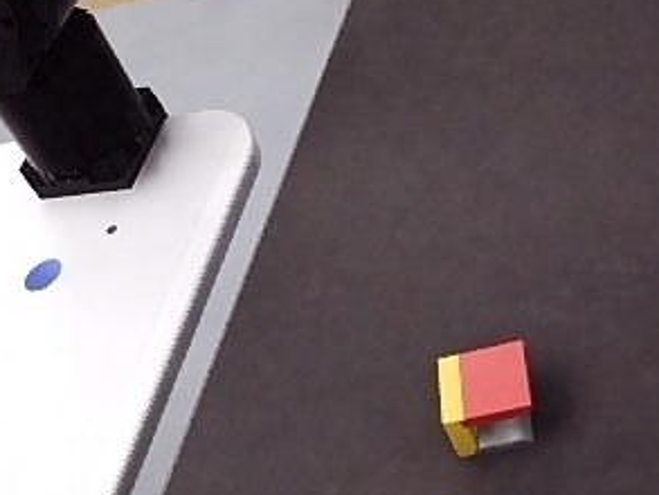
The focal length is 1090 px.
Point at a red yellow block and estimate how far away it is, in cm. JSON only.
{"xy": [480, 401], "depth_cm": 33.8}
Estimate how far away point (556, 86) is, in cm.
45.1
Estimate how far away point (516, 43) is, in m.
0.48
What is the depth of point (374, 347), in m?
0.40
